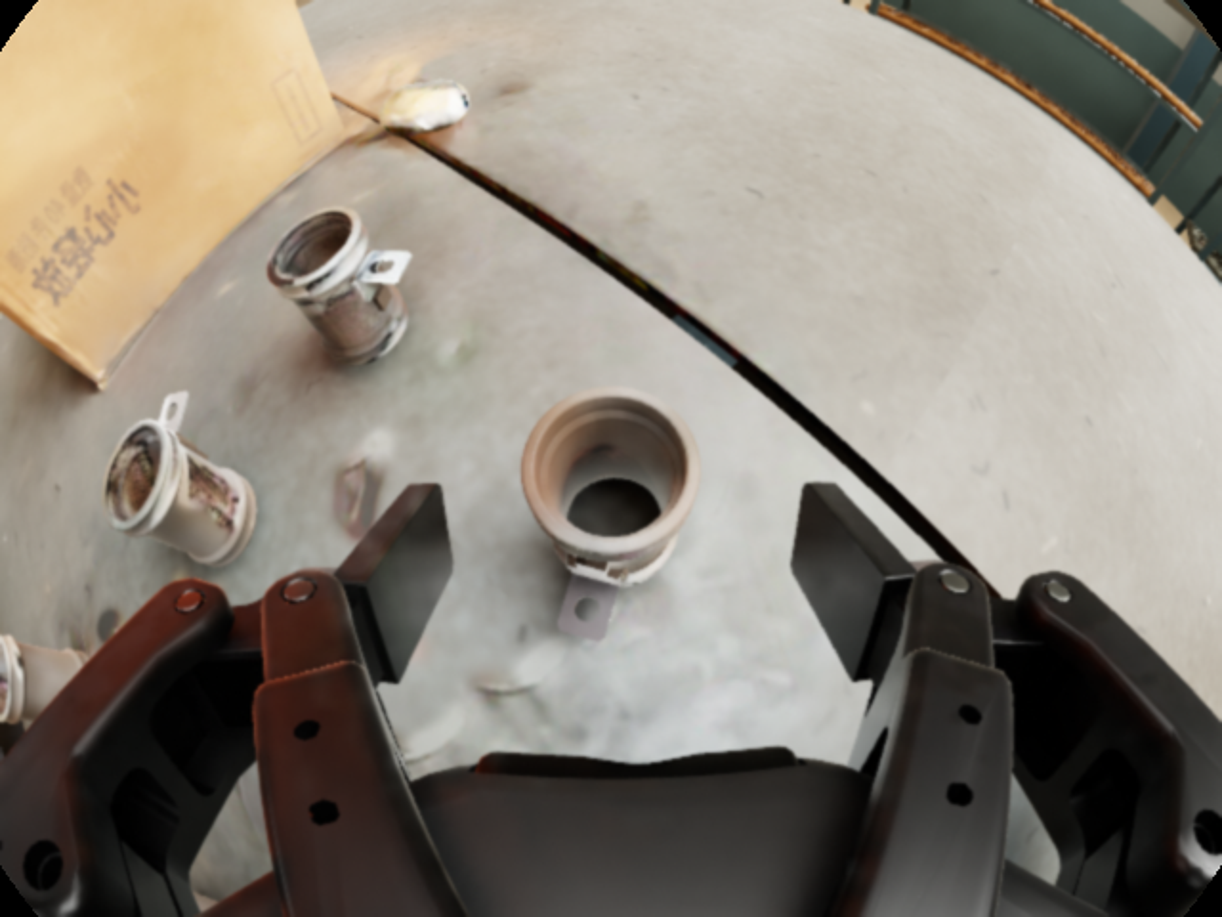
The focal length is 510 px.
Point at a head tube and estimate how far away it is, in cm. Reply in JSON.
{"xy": [590, 425], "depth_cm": 17.7}
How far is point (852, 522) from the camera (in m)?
0.08
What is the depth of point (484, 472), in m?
0.24
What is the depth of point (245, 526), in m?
0.23
